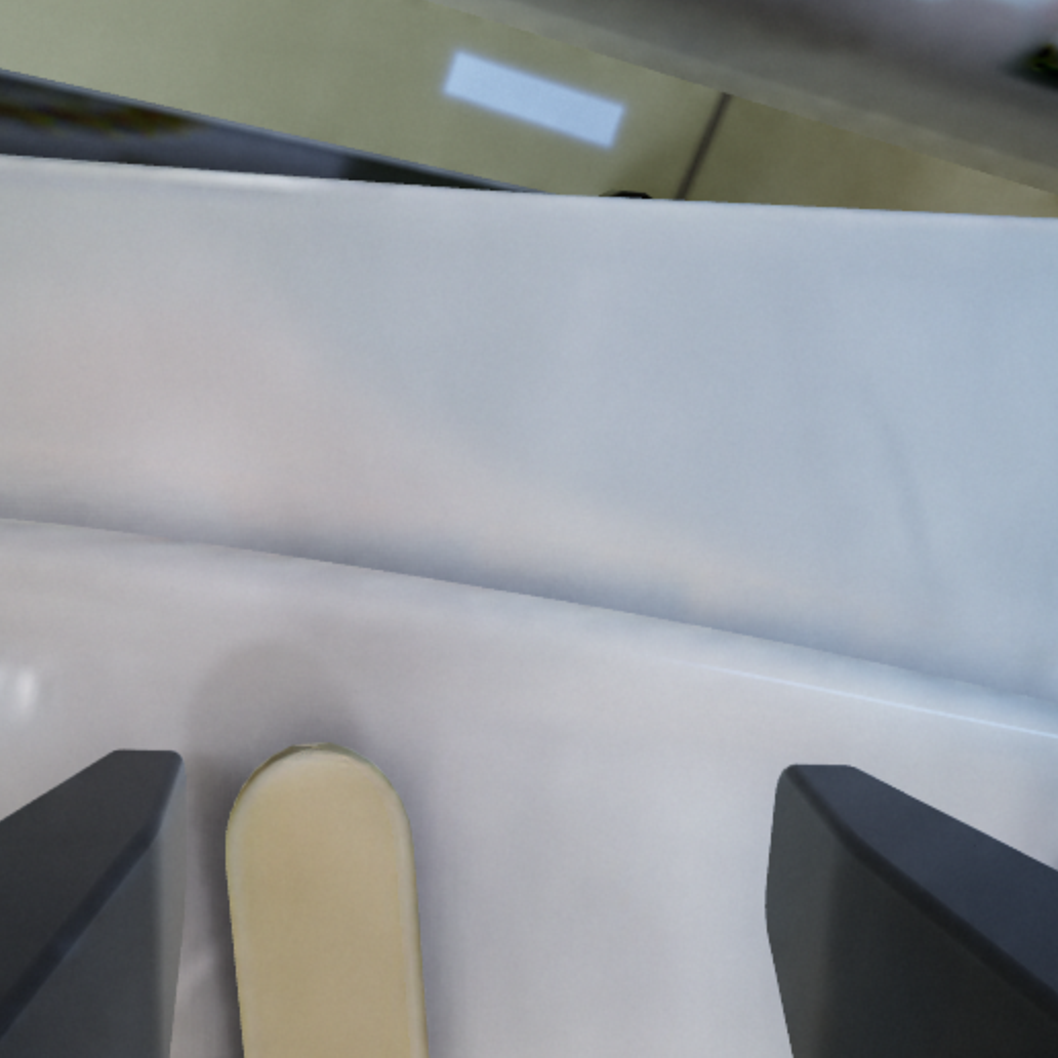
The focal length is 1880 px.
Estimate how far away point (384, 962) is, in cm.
13.9
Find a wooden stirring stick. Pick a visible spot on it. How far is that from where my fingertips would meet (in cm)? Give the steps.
Where the fingertips would meet: pixel (477, 846), depth ≈ 11.0 cm
Wooden stirring stick: pixel (304, 823), depth ≈ 13.6 cm
Forward = object depth − fingertip depth = 13.6 − 11.0 = 2.6 cm
Right of the fingertips ≈ -1.1 cm
Down from the fingertips ≈ 0.4 cm
Straight-line distance = √(forward² + right² + down²) = √(2.6² + (-1.1)² + 0.4²) = 2.9 cm
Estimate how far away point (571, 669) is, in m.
0.150
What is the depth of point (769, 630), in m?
0.158
